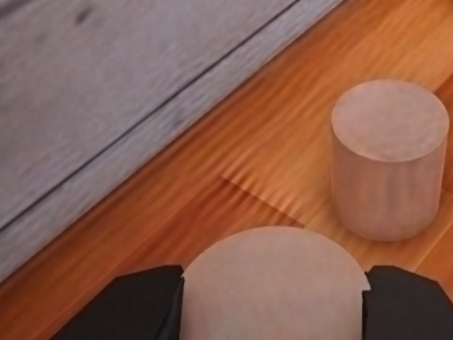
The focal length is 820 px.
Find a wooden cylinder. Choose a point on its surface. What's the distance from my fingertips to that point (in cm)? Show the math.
Where the fingertips would meet: pixel (278, 325), depth ≈ 12.8 cm
Wooden cylinder: pixel (392, 139), depth ≈ 19.2 cm
Forward = object depth − fingertip depth = 19.2 − 12.8 = 6.4 cm
Right of the fingertips ≈ 2.2 cm
Down from the fingertips ≈ -2.7 cm
Distance = √(forward² + right² + down²) = √(6.4² + 2.2² + (-2.7)²) = 7.3 cm
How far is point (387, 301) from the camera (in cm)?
11.4
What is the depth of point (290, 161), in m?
0.228
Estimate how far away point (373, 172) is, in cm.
19.1
